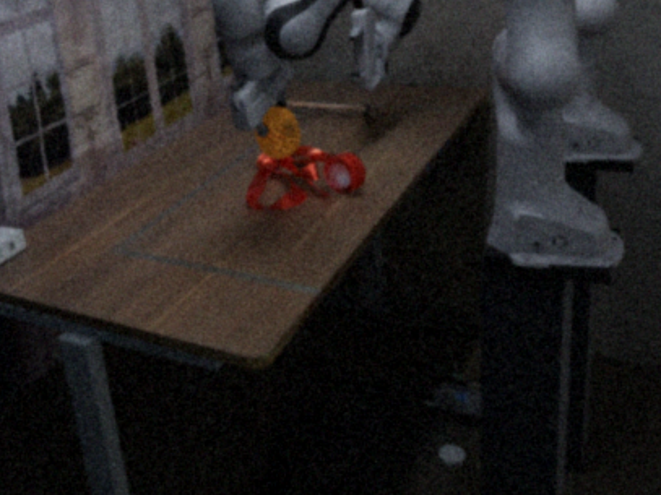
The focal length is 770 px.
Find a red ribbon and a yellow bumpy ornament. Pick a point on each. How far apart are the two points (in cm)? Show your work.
Red ribbon: at (348, 172), depth ~ 170.6 cm
Yellow bumpy ornament: at (273, 143), depth ~ 147.7 cm
Difference across the image ~ 19.2 cm
Depth difference = 170.6 - 147.7 = 22.9 cm
Straight-line distance = sqrt(difference across the image**2 + depth difference**2) = sqrt(19.2**2 + 22.9**2) = 29.9 cm
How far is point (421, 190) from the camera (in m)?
2.59
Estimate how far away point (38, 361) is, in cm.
186.4
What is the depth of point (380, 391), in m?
2.41
